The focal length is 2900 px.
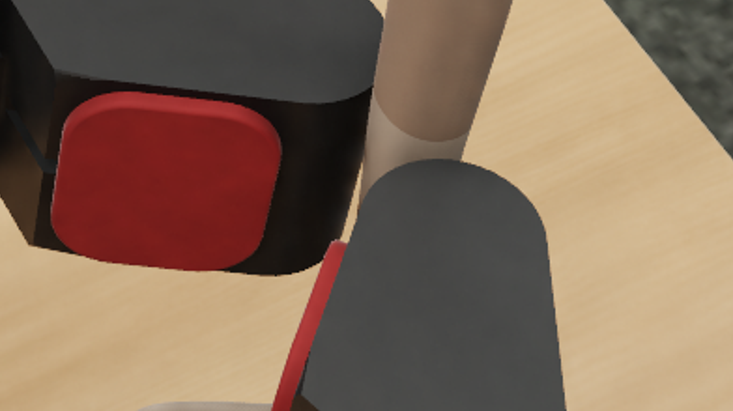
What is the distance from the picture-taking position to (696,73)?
1.596 meters

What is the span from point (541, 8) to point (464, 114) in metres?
0.431

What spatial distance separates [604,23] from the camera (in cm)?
80.8

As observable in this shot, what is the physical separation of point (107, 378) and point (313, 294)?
367 mm

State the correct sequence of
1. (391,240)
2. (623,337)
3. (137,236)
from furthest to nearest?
(623,337) > (137,236) > (391,240)

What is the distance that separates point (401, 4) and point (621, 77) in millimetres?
428

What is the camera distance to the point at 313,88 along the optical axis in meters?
0.393

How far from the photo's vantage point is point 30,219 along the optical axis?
0.411 m

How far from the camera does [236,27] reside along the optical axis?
1.304 feet

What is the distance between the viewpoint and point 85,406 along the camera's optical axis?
728 mm

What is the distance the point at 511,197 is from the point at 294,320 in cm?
36.2

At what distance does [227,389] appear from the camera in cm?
73.2

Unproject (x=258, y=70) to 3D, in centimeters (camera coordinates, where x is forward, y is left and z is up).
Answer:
(39.3, 1.5, 1.8)

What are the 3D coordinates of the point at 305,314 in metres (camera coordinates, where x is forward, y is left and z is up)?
(0.370, 0.008, -0.014)

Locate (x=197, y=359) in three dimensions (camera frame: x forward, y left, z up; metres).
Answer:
(0.737, 0.043, -0.039)

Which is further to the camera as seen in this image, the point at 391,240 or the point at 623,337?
the point at 623,337

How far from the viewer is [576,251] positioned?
76.0cm

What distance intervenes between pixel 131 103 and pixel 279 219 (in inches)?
1.29

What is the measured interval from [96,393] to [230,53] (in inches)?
13.64

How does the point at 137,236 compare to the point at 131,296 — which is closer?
the point at 137,236

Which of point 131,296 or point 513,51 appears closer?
point 131,296

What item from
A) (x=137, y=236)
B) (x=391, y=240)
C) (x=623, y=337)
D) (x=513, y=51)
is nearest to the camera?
(x=391, y=240)

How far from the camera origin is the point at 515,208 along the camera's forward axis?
0.385m
